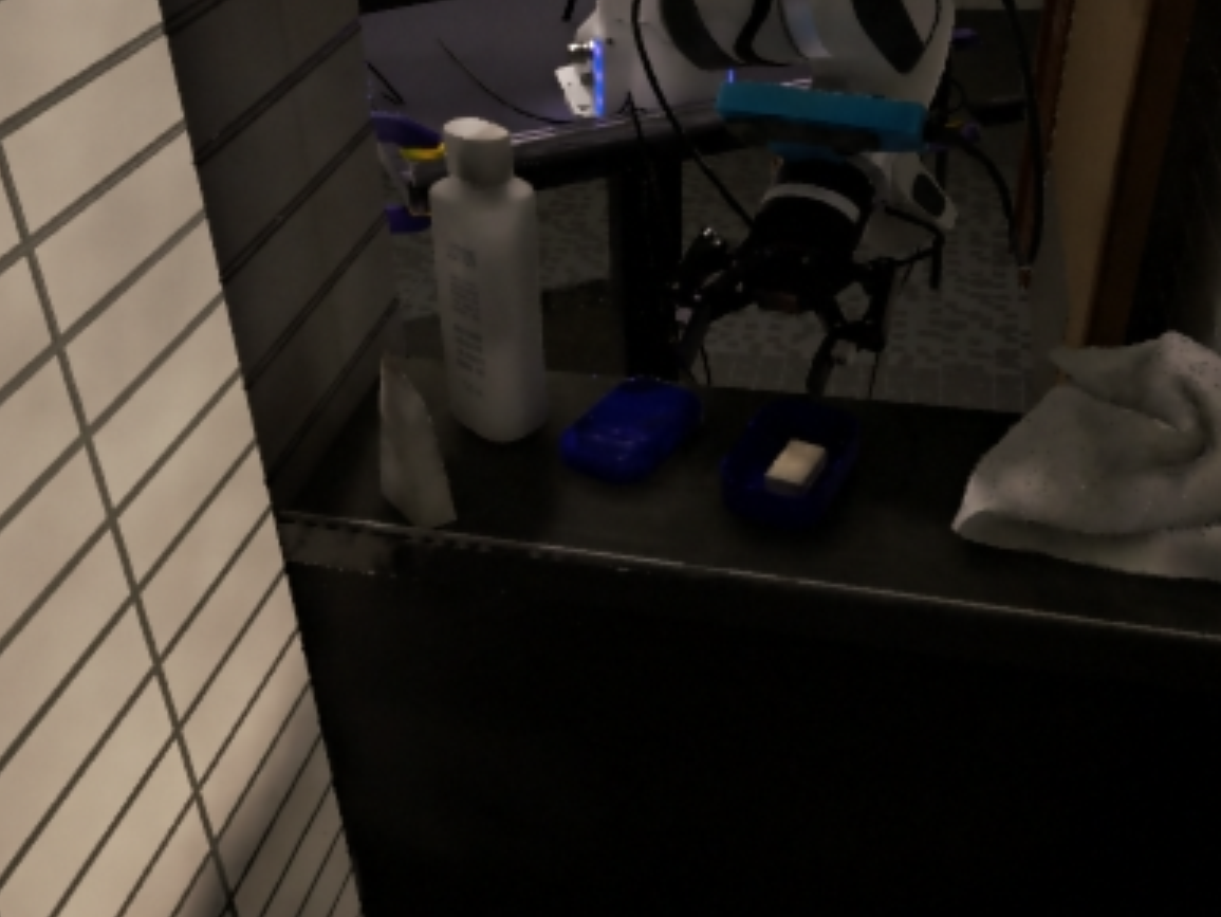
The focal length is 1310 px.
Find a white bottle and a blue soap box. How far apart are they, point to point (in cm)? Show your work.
White bottle: pixel (480, 249), depth ~ 85.0 cm
Blue soap box: pixel (784, 512), depth ~ 81.9 cm
Gap in the image plane ~ 25.4 cm
Depth gap = 85.0 - 81.9 = 3.1 cm
Total distance = sqrt(gap in the image plane**2 + depth gap**2) = sqrt(25.4**2 + 3.1**2) = 25.6 cm
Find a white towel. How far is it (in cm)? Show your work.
Position in the image: (1213, 487)
Opposite edges: (1121, 570), (1142, 343)
Apparent size = sqrt((1142 - 1121)**2 + (570 - 343)**2) = 228 px
Physical size ~ 14.1 cm
Depth = focal length * physical size / apparent size = 1310 * 14.1 / 228 = 81.0 cm
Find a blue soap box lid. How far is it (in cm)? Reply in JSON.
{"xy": [639, 442], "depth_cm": 89.1}
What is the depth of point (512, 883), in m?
1.038
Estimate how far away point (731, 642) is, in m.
0.825
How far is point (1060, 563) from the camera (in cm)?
78.1
